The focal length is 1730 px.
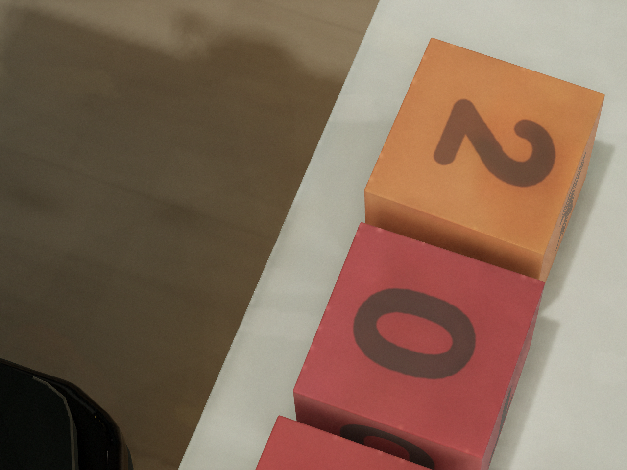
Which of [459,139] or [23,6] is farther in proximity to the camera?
[23,6]

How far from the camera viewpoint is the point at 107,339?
128.6 centimetres

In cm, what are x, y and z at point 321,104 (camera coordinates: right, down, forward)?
(0.6, -10.2, 136.0)

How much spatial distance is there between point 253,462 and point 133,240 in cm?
85.7

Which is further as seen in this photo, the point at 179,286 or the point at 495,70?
the point at 179,286

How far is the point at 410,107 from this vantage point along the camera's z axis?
45.8cm

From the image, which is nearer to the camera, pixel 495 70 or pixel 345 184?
pixel 495 70

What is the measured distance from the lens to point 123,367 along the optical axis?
4.189 feet

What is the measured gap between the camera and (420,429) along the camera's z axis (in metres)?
0.42

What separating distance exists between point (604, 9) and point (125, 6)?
91.8cm

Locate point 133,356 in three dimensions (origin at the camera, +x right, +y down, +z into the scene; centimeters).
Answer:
(-13.3, 9.0, 128.0)

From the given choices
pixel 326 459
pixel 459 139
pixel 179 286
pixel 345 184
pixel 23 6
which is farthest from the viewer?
pixel 23 6

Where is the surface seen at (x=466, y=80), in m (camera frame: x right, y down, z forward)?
(0.041, -0.041, 0.460)

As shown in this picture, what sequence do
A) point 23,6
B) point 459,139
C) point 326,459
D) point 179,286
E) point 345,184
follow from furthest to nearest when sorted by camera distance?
1. point 23,6
2. point 179,286
3. point 345,184
4. point 459,139
5. point 326,459

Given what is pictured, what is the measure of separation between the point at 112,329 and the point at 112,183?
0.12 metres

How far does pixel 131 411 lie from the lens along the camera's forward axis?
1.26m

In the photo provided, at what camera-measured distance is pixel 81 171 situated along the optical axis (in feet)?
4.41

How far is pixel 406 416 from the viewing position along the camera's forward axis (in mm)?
423

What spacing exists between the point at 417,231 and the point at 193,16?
963mm

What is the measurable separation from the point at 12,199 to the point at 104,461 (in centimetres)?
28.3

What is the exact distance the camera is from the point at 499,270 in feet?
1.44

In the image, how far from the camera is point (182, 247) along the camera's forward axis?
51.74 inches

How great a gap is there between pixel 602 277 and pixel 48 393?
0.69m
